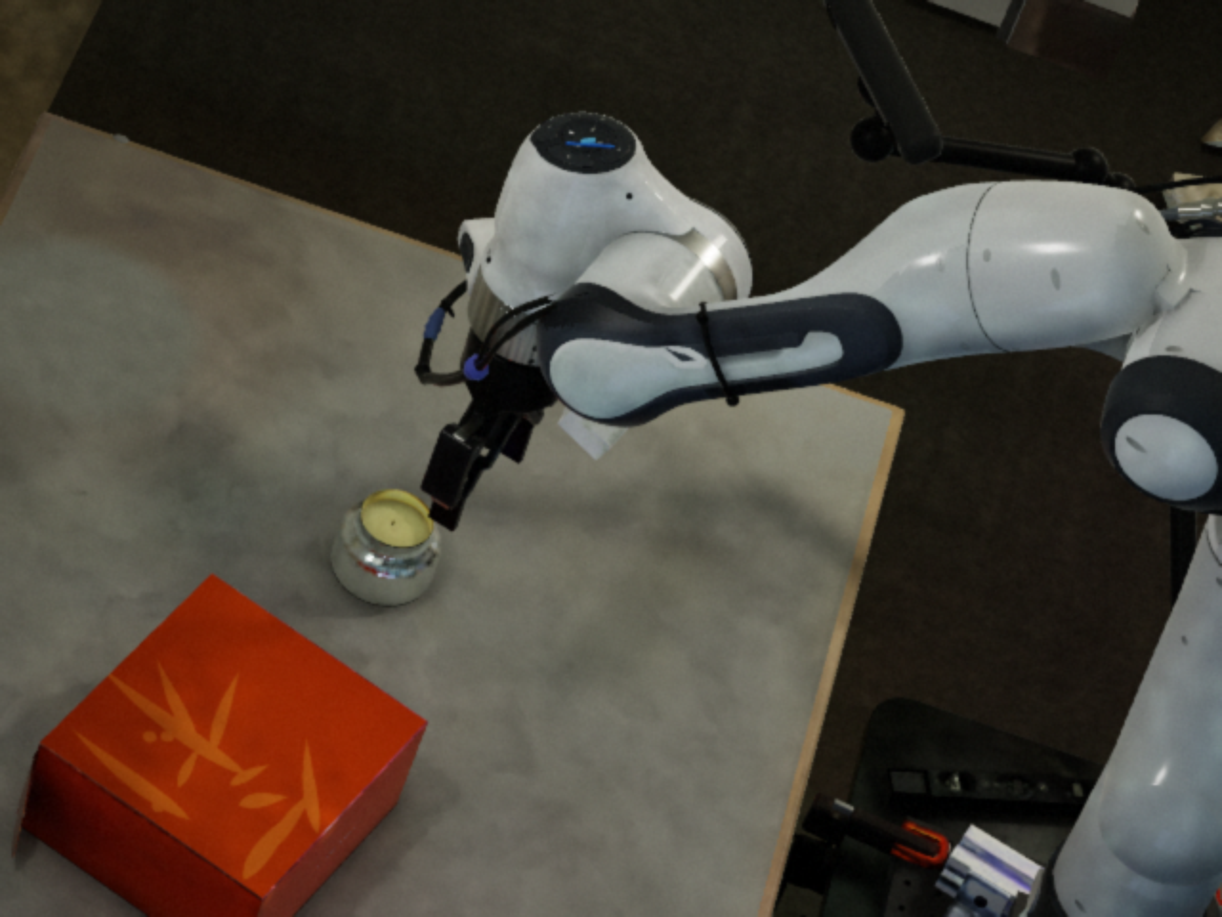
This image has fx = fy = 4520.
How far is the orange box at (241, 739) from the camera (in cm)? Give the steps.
Actual size: about 23.4 cm
Opposite edges: (129, 903), (310, 640)
Apparent size = sqrt((310 - 129)^2 + (903 - 640)^2) = 319 px
Depth = focal length * actual size / apparent size = 4520 * 23.4 / 319 = 331.6 cm
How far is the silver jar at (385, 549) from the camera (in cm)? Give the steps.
Actual size: about 9.1 cm
Opposite edges: (368, 603), (405, 491)
Apparent size = sqrt((405 - 368)^2 + (603 - 491)^2) = 118 px
Depth = focal length * actual size / apparent size = 4520 * 9.1 / 118 = 348.6 cm
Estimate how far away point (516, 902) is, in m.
3.336
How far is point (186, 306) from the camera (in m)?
3.638
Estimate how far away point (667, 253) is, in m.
3.012
